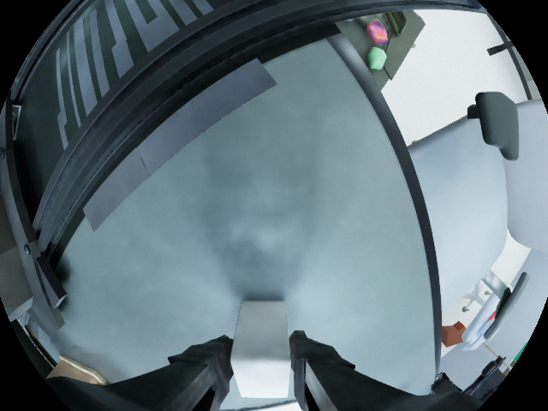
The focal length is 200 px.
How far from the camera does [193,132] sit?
2.97 inches

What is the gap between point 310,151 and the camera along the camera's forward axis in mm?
78

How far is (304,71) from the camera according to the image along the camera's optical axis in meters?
0.071

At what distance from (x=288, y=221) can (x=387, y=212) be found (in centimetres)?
4.7

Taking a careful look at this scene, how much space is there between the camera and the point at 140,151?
0.250 ft

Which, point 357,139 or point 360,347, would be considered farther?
point 360,347

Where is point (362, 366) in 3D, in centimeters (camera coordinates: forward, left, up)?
(10.6, -6.8, -12.2)

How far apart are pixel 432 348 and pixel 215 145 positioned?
238 mm

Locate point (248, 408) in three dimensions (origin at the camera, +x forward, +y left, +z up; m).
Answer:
(0.120, 0.025, -0.198)

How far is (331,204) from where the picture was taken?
0.082 meters

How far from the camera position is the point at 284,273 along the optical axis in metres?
0.088

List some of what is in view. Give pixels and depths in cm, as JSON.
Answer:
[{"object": "white block", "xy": [251, 362], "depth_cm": 5.3}]

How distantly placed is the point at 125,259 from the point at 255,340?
8.3 cm

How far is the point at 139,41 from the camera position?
0.214 ft

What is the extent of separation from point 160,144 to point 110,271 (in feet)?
0.281

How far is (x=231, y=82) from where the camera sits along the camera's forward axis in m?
0.072

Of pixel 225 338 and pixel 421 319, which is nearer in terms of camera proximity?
pixel 225 338
